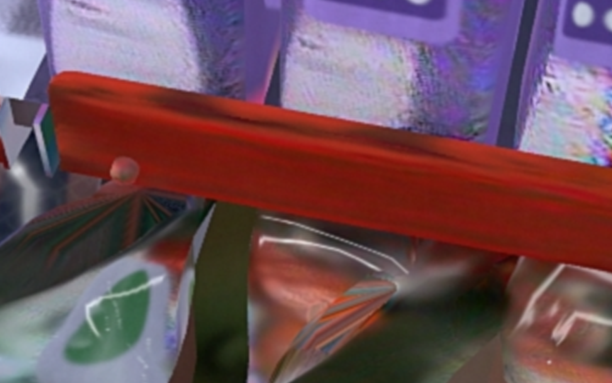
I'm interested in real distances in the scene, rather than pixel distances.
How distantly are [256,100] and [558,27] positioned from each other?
4.53 inches

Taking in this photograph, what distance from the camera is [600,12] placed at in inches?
15.47

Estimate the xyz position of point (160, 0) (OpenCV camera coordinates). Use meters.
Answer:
(-0.046, -0.060, 0.430)

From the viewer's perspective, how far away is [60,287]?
629 millimetres

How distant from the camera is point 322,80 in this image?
1.446 feet

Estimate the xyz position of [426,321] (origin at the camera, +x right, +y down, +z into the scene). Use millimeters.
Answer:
(56, 60, 626)

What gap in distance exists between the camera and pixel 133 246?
644 millimetres

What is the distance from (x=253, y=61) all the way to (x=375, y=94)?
4.4cm

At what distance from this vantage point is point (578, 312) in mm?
623

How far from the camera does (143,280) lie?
2.044ft

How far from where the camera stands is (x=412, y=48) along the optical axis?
42.2 cm

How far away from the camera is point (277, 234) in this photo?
25.69 inches

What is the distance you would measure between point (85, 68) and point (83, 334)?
188 mm

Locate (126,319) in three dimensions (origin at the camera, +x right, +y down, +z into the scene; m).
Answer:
(-0.082, 0.058, 0.619)

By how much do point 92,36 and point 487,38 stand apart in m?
0.131

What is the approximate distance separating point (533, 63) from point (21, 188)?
0.333m

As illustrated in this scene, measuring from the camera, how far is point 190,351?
77.5 cm

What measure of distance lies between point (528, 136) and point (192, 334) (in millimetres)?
371
